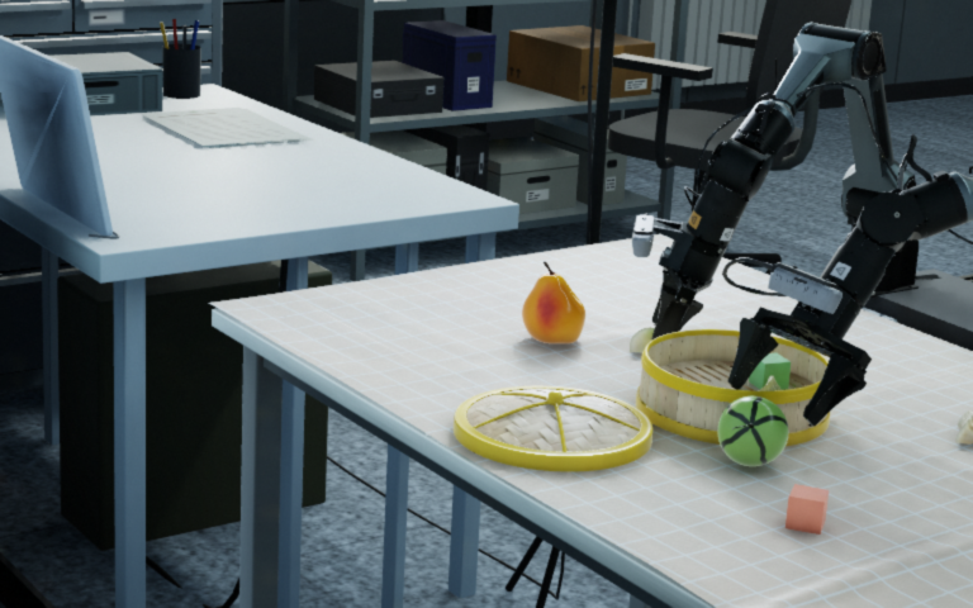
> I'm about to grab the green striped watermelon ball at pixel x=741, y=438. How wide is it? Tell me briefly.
7 centimetres, roughly.
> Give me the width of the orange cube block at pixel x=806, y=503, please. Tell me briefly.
4 centimetres
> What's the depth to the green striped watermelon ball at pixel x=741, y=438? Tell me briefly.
Close to 196 centimetres.
